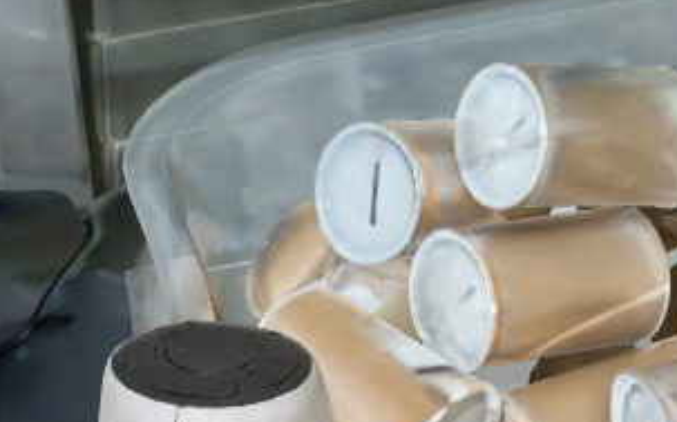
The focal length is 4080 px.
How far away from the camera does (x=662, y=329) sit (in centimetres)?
194.2

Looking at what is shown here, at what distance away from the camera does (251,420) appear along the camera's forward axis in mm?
1370

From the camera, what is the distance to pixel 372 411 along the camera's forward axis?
5.777 feet

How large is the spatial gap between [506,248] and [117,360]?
1.356 feet

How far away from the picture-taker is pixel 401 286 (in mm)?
1889

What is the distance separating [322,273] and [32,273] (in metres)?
0.139

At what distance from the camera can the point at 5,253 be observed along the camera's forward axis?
71.61 inches

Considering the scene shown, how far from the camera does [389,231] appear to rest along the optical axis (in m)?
1.821

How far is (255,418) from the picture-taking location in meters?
1.371

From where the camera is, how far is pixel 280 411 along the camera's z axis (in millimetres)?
1376

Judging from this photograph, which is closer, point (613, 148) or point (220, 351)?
point (220, 351)

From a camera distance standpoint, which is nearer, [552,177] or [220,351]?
[220,351]

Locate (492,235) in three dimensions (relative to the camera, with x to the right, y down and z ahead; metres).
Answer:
(0.068, 0.011, 1.789)

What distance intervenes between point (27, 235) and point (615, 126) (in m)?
0.268

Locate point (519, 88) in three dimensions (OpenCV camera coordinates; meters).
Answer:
(0.079, -0.054, 1.790)

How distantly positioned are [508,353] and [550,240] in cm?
5.4
